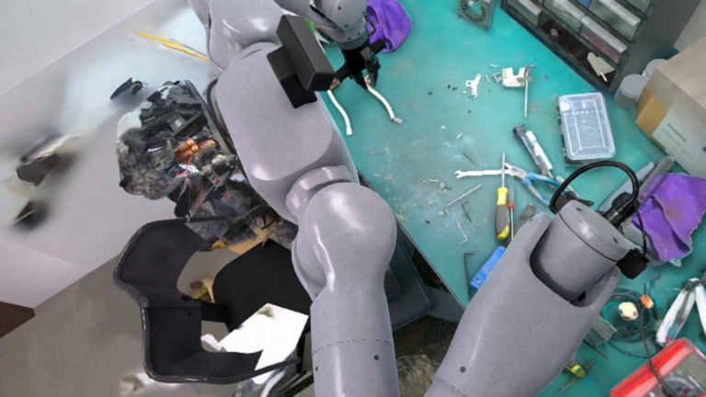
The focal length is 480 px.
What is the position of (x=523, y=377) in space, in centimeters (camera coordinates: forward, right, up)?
(45.5, 16.1, -16.8)

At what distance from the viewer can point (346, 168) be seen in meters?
0.655

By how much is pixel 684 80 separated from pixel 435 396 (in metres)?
0.807

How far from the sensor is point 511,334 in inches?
18.24

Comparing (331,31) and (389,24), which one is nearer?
(331,31)

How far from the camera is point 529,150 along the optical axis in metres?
1.075

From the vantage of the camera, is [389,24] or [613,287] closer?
[613,287]

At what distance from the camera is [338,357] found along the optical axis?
50.0cm

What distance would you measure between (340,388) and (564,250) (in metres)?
0.269

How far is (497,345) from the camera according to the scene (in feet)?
1.512

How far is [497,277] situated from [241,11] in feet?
1.752

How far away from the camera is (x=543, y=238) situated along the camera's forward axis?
520 mm

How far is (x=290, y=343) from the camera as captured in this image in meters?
1.349

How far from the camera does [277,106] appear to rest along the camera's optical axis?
647 millimetres

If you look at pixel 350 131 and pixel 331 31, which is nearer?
pixel 331 31

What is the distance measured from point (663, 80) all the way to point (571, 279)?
64.2cm

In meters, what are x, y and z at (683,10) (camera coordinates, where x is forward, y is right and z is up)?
(0.951, 0.651, 0.371)
